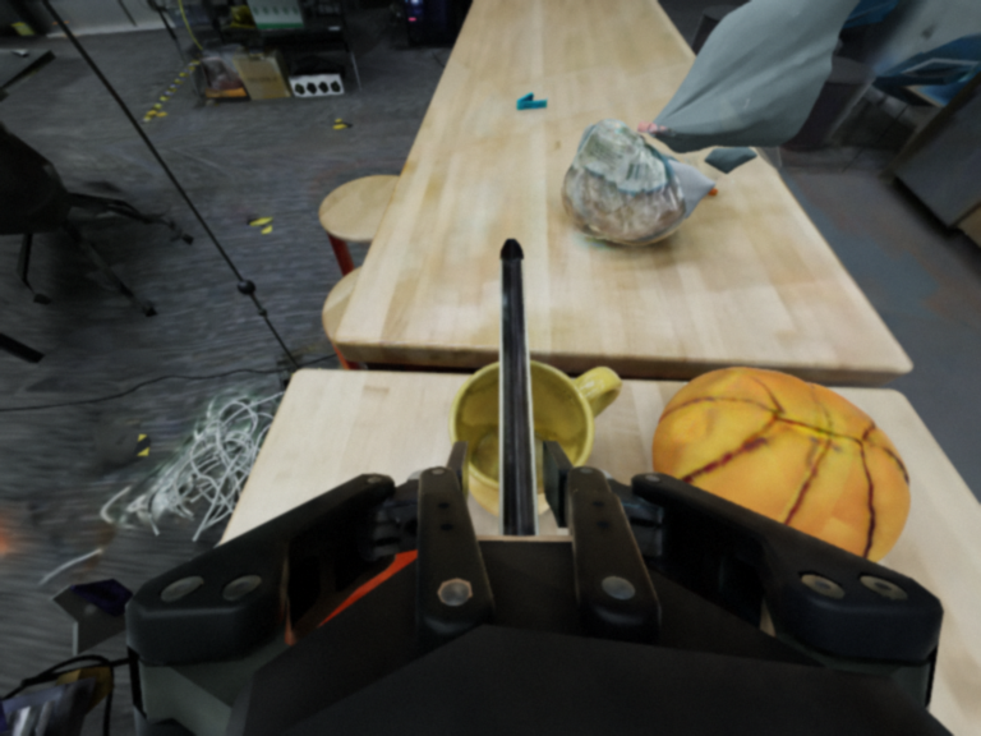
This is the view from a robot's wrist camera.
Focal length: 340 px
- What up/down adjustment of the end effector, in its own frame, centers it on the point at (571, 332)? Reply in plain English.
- For the arm to point straight at the point at (571, 332), its up/down shift in the gripper frame is 2.5 inches up.
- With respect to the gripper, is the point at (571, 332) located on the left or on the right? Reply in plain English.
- The answer is right.
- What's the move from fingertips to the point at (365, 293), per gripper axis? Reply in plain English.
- 6.1 inches left, 4.3 inches up and 10.2 inches forward from the fingertips.
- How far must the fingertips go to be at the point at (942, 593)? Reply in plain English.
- It's 13.3 inches.
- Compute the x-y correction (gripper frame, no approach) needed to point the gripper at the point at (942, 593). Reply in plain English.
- To center the point at (942, 593) on the tool axis, the gripper moves 12.1 inches right and 4.7 inches down.
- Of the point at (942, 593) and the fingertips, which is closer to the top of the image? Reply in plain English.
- The fingertips are closer to the top edge than the point at (942, 593).
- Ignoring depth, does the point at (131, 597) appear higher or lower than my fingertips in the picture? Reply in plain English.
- In the picture, the point at (131, 597) appears lower than the fingertips.
